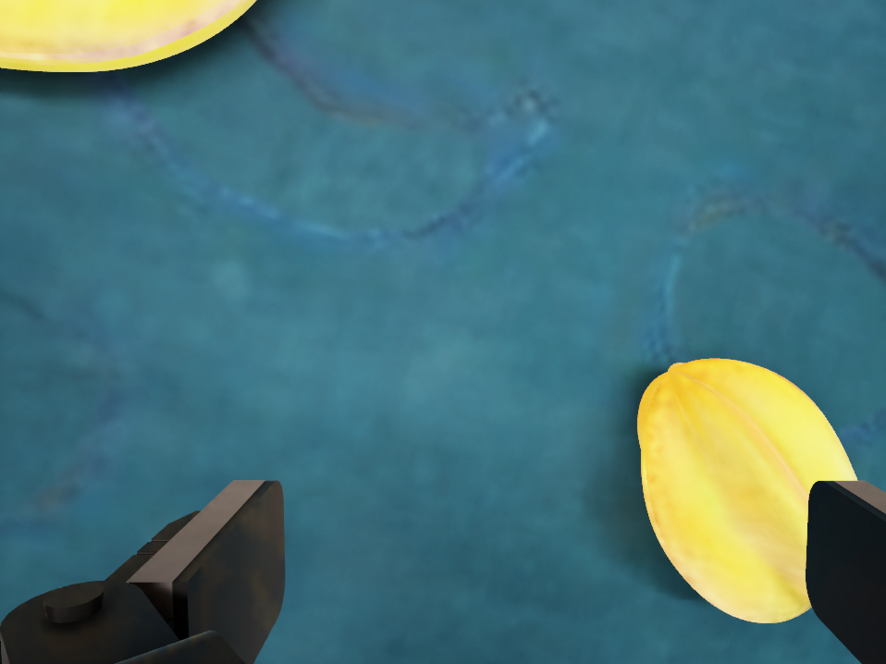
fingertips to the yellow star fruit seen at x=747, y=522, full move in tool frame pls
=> 7.4 cm right / 3.8 cm down / 9.5 cm forward
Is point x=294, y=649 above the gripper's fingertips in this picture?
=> no
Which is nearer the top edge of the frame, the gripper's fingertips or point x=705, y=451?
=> point x=705, y=451
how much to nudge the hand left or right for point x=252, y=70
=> 8.8 cm left
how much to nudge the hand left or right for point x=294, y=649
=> 7.7 cm left
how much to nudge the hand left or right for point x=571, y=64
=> 2.4 cm right
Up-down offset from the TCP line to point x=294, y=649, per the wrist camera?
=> 9.8 cm down
